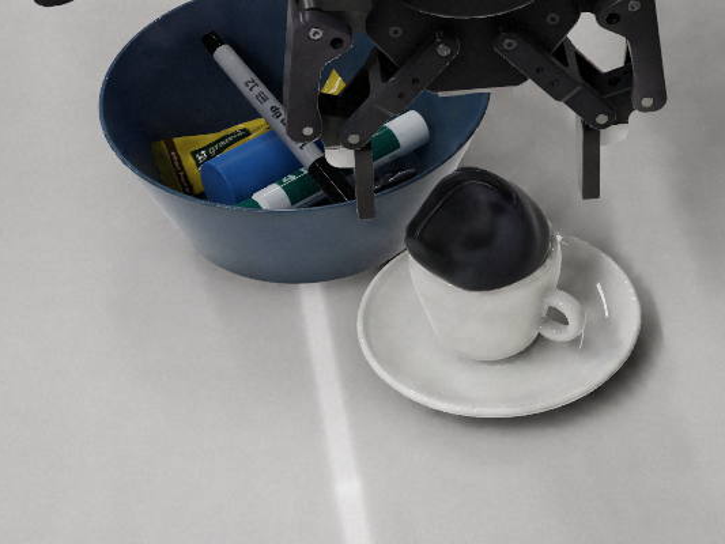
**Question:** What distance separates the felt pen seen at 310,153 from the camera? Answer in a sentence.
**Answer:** Its depth is about 1257mm.

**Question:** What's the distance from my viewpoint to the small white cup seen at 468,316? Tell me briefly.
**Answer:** Estimated at 1156mm.

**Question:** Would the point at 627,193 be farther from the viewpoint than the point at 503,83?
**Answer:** Yes.

